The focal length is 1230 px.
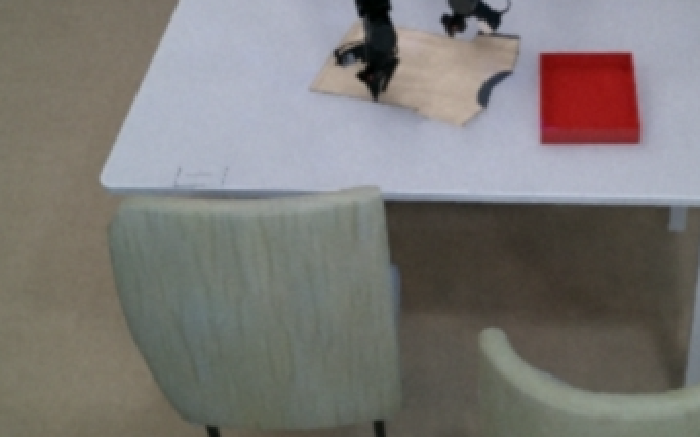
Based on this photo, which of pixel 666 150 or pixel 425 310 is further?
pixel 425 310

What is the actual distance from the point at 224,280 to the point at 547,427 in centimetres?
68.4

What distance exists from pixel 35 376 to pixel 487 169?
1416mm

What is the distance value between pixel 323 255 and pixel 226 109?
0.784 meters

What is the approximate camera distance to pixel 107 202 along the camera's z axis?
12.507ft

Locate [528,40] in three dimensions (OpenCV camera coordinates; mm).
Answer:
(433, -434, 2953)

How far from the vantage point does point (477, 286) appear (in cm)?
338.7

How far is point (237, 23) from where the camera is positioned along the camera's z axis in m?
3.125

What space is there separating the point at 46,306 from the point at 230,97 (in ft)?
3.230

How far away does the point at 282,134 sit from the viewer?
109.13 inches

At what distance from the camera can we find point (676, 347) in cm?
314.9

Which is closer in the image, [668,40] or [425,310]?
[668,40]

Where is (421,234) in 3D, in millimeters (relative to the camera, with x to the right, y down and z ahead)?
(209, 48, 3562)

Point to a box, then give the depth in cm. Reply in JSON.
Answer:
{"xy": [567, 83], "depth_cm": 280.3}

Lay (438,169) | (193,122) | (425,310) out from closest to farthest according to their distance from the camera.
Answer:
1. (438,169)
2. (193,122)
3. (425,310)

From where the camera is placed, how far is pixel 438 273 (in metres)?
3.438

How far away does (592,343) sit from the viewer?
3.190 m

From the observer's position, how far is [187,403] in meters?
2.500
